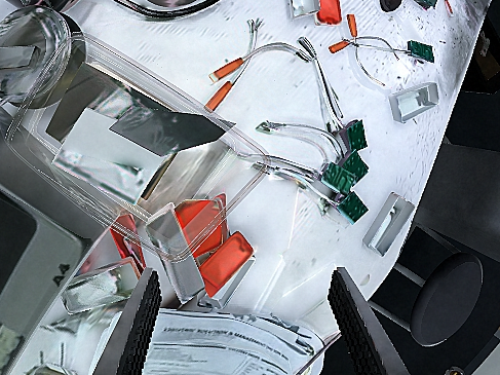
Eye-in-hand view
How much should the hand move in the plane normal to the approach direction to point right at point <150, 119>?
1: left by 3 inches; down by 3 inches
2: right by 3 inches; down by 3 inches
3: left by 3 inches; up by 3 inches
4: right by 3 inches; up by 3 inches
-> 3: left by 3 inches; up by 3 inches
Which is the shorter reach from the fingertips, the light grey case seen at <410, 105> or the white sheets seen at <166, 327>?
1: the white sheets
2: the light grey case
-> 1: the white sheets
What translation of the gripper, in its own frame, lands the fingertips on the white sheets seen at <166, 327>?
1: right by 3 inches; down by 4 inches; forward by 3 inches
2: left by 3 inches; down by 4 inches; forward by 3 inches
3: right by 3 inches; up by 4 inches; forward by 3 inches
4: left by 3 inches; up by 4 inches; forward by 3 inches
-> 2: left by 3 inches; down by 4 inches; forward by 3 inches
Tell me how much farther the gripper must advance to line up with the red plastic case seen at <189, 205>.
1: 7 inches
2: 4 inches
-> 2: 4 inches
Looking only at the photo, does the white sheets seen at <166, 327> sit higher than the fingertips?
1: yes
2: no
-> 2: no
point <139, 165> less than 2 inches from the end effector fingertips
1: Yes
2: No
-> 2: No
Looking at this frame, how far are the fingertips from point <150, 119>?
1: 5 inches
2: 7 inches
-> 1: 5 inches
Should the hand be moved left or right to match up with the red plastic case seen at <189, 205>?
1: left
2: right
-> 1: left
